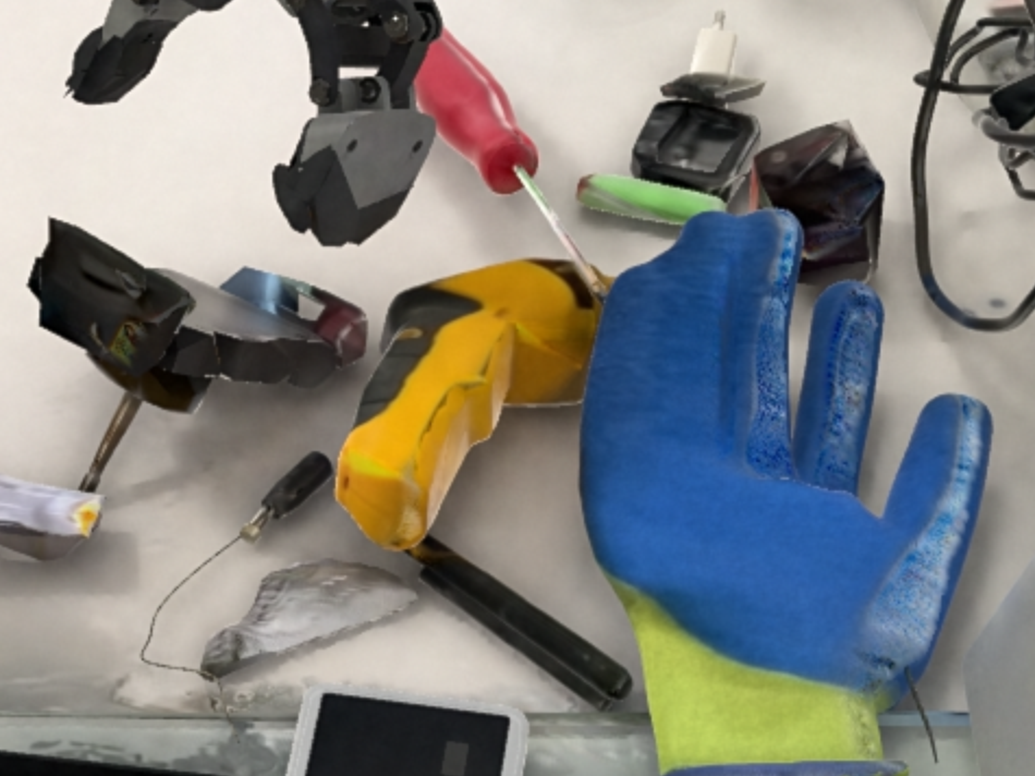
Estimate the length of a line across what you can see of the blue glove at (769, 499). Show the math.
Real size ≈ 13.7 cm
Opposite edges: (584, 516), (984, 480)
Size in the image = √((984 - 584)² + (516 - 480)²) = 402 px
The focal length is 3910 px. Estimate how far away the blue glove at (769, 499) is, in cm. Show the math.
Distance from the camera = focal length · real size / size in the image = 3910 · 13.7 / 402 = 133.3 cm
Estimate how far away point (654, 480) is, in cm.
129.5
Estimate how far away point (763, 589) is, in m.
1.267
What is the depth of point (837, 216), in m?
1.406
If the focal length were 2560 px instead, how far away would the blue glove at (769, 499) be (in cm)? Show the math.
Distance from the camera = focal length · real size / size in the image = 2560 · 13.7 / 402 = 87.2 cm
